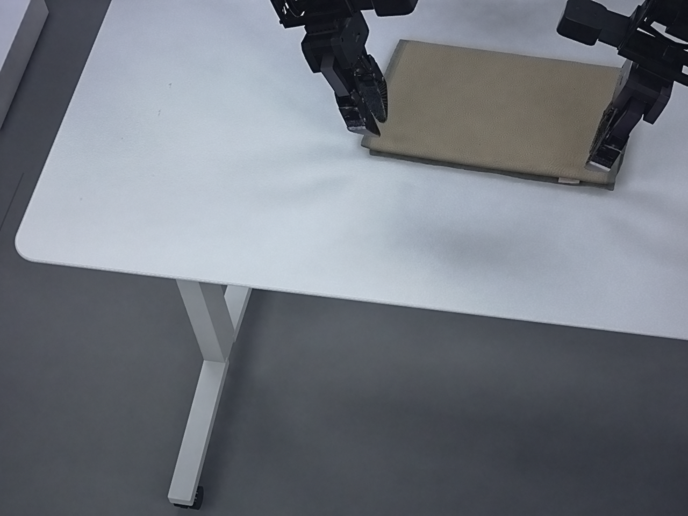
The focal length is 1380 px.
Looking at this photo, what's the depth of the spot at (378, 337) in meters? That's 2.61 m.
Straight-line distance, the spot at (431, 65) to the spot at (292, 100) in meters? Estimated: 0.20 m.
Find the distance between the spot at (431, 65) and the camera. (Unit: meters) I'd say 1.91 m.
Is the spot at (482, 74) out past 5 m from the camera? no
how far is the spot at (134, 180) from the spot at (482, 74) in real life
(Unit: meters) Approximately 0.50 m.
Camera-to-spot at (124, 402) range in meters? 2.58 m or so.
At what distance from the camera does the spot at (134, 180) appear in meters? About 1.86 m.
